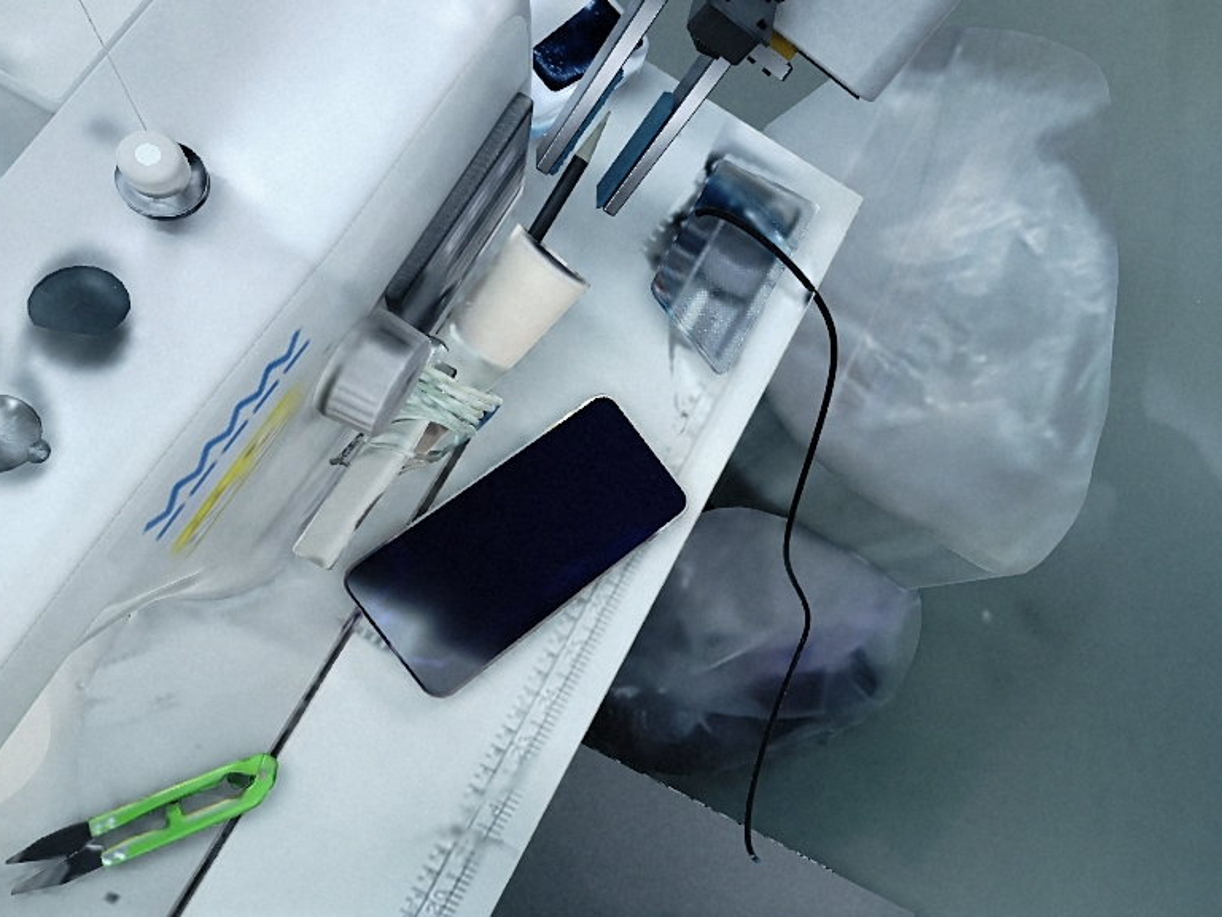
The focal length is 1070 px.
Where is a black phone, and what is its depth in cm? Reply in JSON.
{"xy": [552, 499], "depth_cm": 52.6}
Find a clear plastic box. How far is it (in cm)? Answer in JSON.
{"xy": [735, 279], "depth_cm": 57.8}
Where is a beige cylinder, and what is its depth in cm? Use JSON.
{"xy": [503, 311], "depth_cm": 45.1}
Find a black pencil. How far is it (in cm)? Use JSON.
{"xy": [564, 185], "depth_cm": 45.8}
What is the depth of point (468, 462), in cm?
52.8
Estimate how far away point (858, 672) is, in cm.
125.5
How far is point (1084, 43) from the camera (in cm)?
165.5
